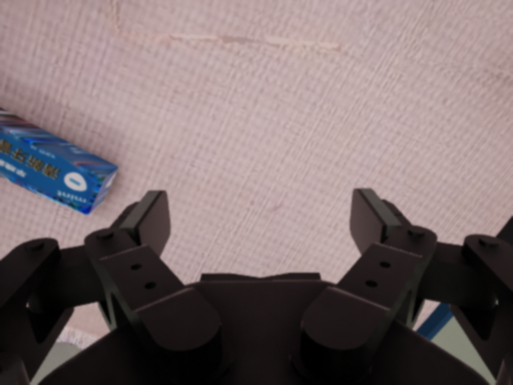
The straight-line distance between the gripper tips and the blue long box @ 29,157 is 30.0 centimetres.
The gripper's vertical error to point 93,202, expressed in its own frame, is 8.1 centimetres down.
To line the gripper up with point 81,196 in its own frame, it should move 18.1 centimetres left and 7.4 centimetres down.
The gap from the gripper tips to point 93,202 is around 26.9 centimetres.
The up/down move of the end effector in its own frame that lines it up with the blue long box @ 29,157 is 3.4 centimetres down.
